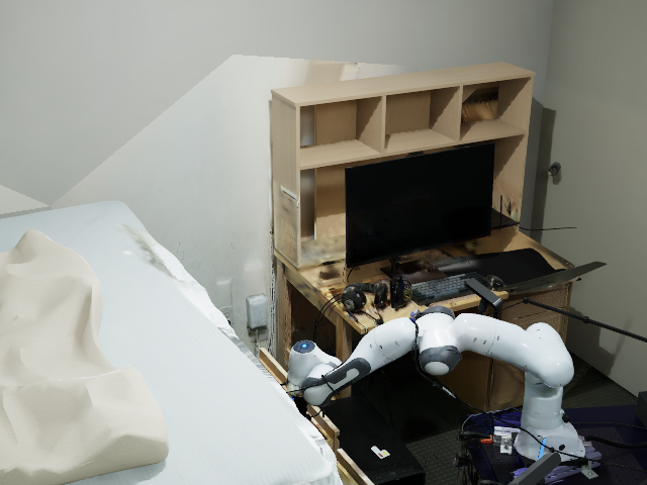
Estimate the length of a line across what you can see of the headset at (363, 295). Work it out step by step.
True size ≈ 19.0 cm
Endpoints: (345, 307), (384, 282)
Size in the image = √((384 − 345)² + (307 − 282)²) = 46 px
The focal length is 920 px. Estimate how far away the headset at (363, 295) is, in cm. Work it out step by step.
Depth = focal length × true size ÷ size in the image = 920 × 19.0 ÷ 46 = 380.0 cm
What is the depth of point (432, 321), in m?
2.68
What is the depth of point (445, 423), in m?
4.33
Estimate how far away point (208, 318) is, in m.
2.86
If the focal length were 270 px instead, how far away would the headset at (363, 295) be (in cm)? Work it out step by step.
Depth = focal length × true size ÷ size in the image = 270 × 19.0 ÷ 46 = 111.5 cm
